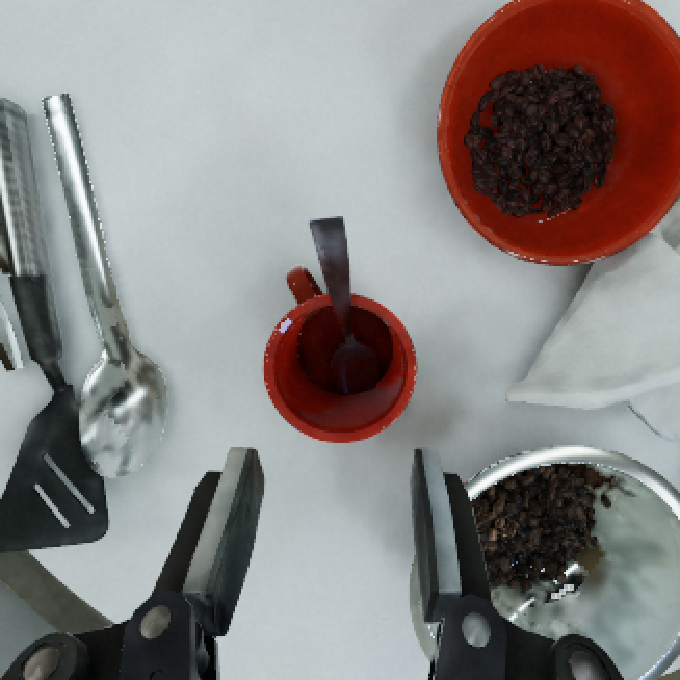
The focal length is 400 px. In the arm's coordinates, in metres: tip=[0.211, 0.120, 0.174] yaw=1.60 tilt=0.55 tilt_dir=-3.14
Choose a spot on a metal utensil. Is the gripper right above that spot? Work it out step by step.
Metal utensil: at (352, 377)
Where the gripper would land: (352, 355)
Error right in the image ~ -0.001 m
Error up in the image ~ -0.019 m
Image right, in the arm's axes = (cos(yaw), sin(yaw)) = (cos(1.60), sin(1.60)) = (-0.029, 1.000)
Image up, in the arm's axes = (-sin(yaw), cos(yaw)) = (-1.000, -0.029)
Move = error right * image right + error up * image up = -0.001 * (-0.029, 1.000) + (-0.019) * (-1.000, -0.029) = (0.019, 0.000) m
New position = tip + move = (0.211, 0.120) + (0.019, 0.000) = (0.230, 0.120) m
Distance to move = sqrt(0.019**2 + 0.000**2) = 0.019 m
Lined up (within 0.02 m)? 0.019 < 0.02, so yes
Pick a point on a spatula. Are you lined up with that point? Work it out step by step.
Spatula: at (25, 254)
Where the gripper would land: (352, 355)
Error right in the image ~ -0.230 m
Error up in the image ~ 0.073 m
Image right, in the arm's axes = (cos(yaw), sin(yaw)) = (cos(1.60), sin(1.60)) = (-0.029, 1.000)
Image up, in the arm's axes = (-sin(yaw), cos(yaw)) = (-1.000, -0.029)
Move = error right * image right + error up * image up = -0.230 * (-0.029, 1.000) + 0.073 * (-1.000, -0.029) = (-0.066, -0.232) m
New position = tip + move = (0.211, 0.120) + (-0.066, -0.232) = (0.145, -0.112) m
Distance to move = sqrt((-0.066)**2 + (-0.232)**2) = 0.241 m
Lined up (within 0.02 m)? 0.241 >= 0.02, so no
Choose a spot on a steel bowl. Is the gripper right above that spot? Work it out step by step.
Steel bowl: at (654, 550)
Where the gripper would land: (352, 355)
Error right in the image ~ 0.220 m
Error up in the image ~ -0.139 m
Image right, in the arm's axes = (cos(yaw), sin(yaw)) = (cos(1.60), sin(1.60)) = (-0.029, 1.000)
Image up, in the arm's axes = (-sin(yaw), cos(yaw)) = (-1.000, -0.029)
Move = error right * image right + error up * image up = 0.220 * (-0.029, 1.000) + (-0.139) * (-1.000, -0.029) = (0.133, 0.224) m
New position = tip + move = (0.211, 0.120) + (0.133, 0.224) = (0.344, 0.344) m
Distance to move = sqrt(0.133**2 + 0.224**2) = 0.261 m
Lined up (within 0.02 m)? 0.261 >= 0.02, so no
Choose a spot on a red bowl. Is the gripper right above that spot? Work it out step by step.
Red bowl: at (562, 25)
Where the gripper would land: (352, 355)
Error right in the image ~ 0.134 m
Error up in the image ~ 0.216 m
Image right, in the arm's axes = (cos(yaw), sin(yaw)) = (cos(1.60), sin(1.60)) = (-0.029, 1.000)
Image up, in the arm's axes = (-sin(yaw), cos(yaw)) = (-1.000, -0.029)
Move = error right * image right + error up * image up = 0.134 * (-0.029, 1.000) + 0.216 * (-1.000, -0.029) = (-0.220, 0.128) m
New position = tip + move = (0.211, 0.120) + (-0.220, 0.128) = (-0.009, 0.248) m
Distance to move = sqrt((-0.220)**2 + 0.128**2) = 0.255 m
Lined up (within 0.02 m)? 0.255 >= 0.02, so no
